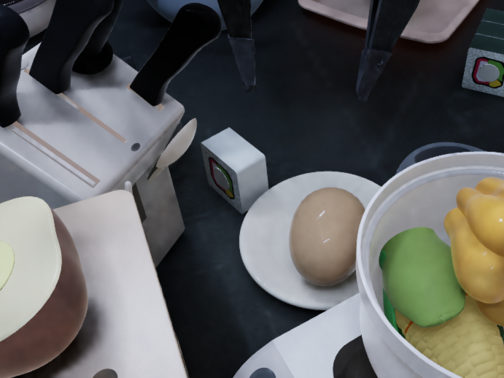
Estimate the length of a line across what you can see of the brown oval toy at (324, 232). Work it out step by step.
True span ~ 5.1 cm
Opposite edges: (316, 285), (332, 187)
Span in pixels = sqrt((332 - 316)**2 + (285 - 187)**2) = 99 px
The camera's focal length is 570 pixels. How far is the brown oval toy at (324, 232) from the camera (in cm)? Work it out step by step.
Distance from the camera = focal length * true span / span in pixels = 570 * 5.1 / 99 = 29.4 cm
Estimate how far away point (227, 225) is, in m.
0.347
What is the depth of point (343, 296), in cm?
29.9
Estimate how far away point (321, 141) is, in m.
0.404
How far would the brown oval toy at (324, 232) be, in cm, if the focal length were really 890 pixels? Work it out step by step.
Distance from the camera = focal length * true span / span in pixels = 890 * 5.1 / 99 = 45.8 cm
